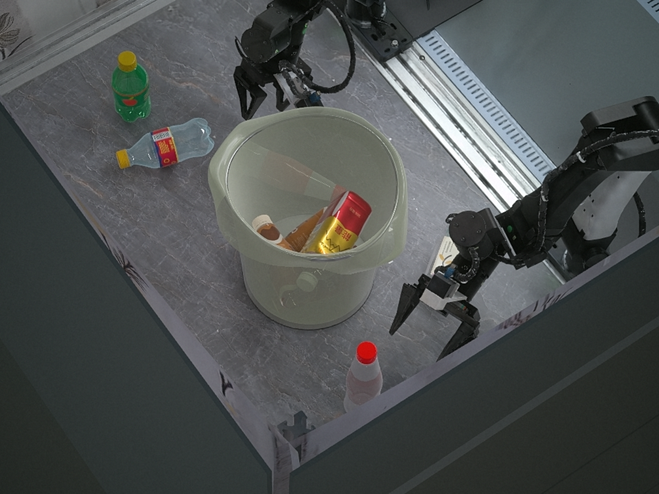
How much farther the green plastic bottle at <125, 95> is than point <579, 360> from the camera: 0.94 m.
The depth gap between point <219, 492> and the farther point <445, 33> is 1.15 m.
In camera coordinates, the clear plastic bottle at <169, 145> has a depth of 3.06 m.
Of point <656, 242> and point <520, 23>, the camera is farther from point <520, 23>.
Looking through the camera, point <86, 143> is about 3.13 m away.
Point <114, 226> has a depth from the camera of 3.05 m.
The green plastic bottle at <125, 95> and the clear plastic bottle at <169, 145> are 0.11 m apart.
